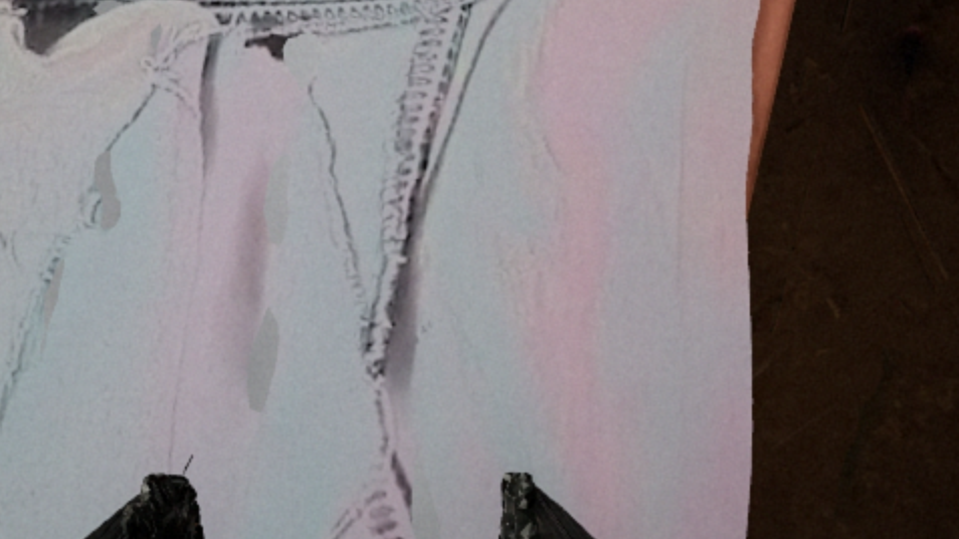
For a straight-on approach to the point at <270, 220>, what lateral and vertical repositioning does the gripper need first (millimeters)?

left 22 mm, up 2 mm

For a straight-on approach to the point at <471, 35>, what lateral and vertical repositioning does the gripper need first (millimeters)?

right 28 mm, up 44 mm

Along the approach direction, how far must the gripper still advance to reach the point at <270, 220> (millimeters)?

97 mm

